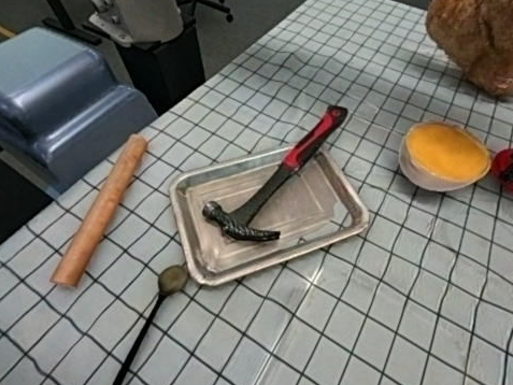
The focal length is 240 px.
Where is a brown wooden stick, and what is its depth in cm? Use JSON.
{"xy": [69, 261], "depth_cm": 28.5}
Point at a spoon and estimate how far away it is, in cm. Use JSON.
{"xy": [171, 274], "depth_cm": 29.0}
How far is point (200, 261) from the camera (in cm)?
30.4
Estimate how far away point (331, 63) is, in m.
0.520
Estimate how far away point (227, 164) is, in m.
0.366
